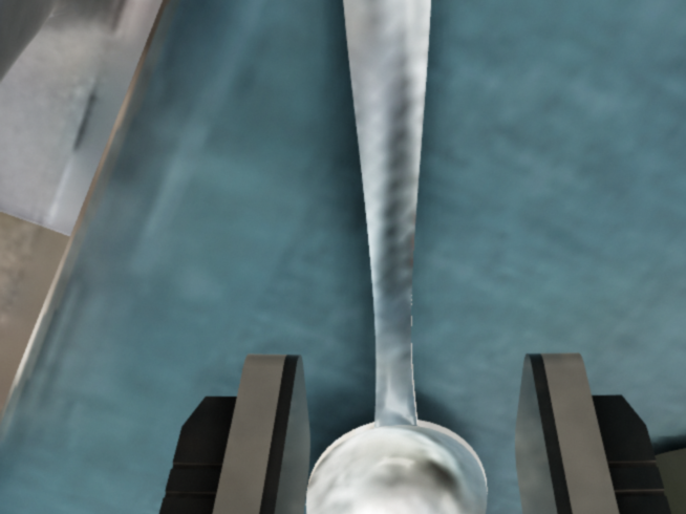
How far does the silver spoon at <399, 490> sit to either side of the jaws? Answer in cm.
left 0.2

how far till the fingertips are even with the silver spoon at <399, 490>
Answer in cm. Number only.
4.8

